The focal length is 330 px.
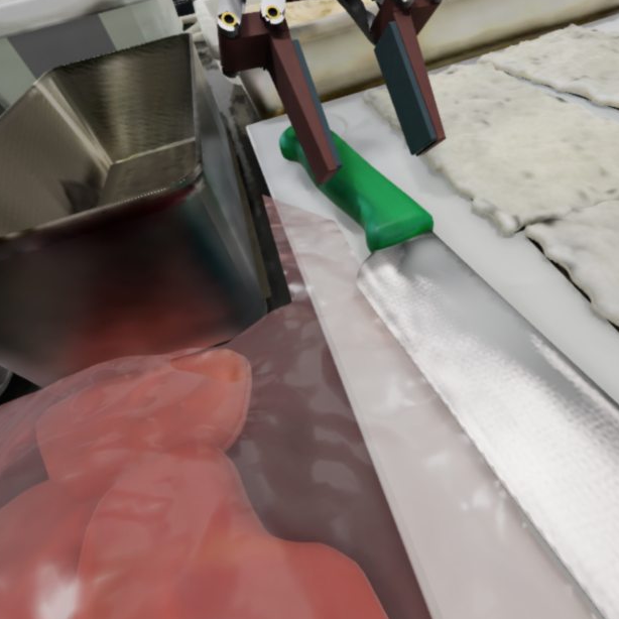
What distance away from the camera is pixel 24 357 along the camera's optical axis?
13.0cm

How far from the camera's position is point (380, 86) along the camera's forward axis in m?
0.27

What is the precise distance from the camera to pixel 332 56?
0.789 ft

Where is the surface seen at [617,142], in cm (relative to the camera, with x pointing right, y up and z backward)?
(17.1, 9.5, -16.6)

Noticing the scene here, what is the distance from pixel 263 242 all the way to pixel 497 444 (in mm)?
144

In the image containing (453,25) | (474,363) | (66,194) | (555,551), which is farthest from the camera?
(453,25)

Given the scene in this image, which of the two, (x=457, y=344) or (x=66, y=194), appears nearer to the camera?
(x=457, y=344)

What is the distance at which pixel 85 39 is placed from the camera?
22.5 centimetres

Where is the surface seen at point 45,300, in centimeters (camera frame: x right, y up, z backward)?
(-8.7, 0.6, -11.2)

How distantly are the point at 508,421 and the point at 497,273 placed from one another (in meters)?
0.07

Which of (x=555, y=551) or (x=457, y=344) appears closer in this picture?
(x=555, y=551)

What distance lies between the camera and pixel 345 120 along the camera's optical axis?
9.77 inches

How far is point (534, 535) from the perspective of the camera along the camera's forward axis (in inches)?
3.95

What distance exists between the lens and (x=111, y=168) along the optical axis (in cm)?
25.5

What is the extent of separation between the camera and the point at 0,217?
5.87 inches

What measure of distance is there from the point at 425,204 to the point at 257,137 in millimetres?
160

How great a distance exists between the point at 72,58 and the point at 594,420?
380 millimetres
